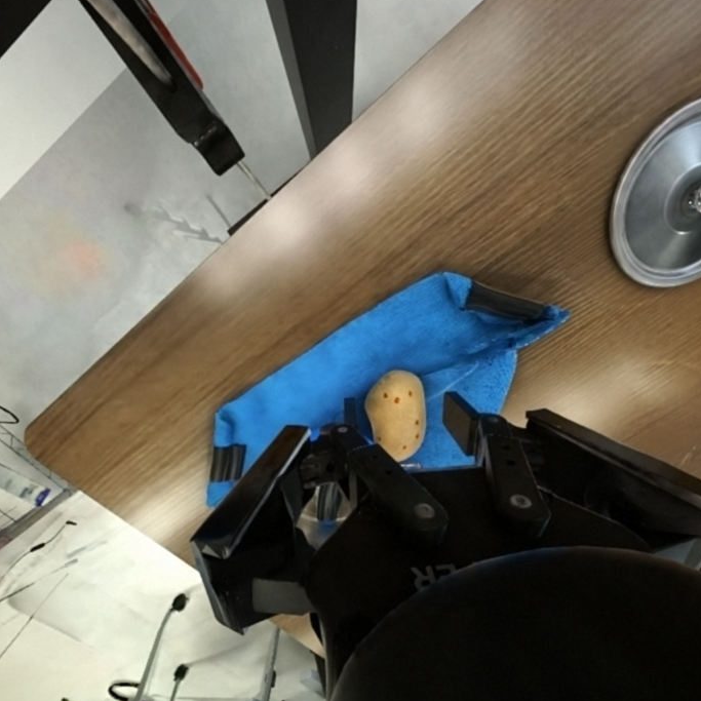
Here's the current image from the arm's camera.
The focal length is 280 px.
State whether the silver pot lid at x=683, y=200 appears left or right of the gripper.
right
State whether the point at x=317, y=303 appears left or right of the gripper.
left
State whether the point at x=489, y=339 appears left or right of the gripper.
right
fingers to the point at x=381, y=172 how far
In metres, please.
0.133 m
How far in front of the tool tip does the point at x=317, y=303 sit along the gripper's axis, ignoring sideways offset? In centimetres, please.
3.4 cm
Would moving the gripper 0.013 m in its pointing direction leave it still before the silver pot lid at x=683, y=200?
yes
